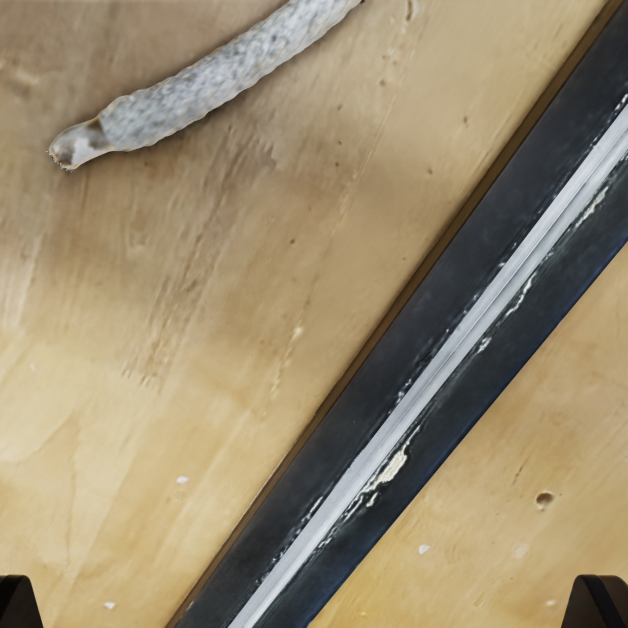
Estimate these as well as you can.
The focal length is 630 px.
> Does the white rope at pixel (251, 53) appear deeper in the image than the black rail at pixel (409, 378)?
no
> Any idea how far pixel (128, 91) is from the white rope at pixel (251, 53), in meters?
0.057 meters
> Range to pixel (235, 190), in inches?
10.9 inches
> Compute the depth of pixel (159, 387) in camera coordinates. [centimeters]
31.5 centimeters
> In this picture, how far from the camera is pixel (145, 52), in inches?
9.9 inches
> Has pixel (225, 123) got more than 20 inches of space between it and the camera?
no
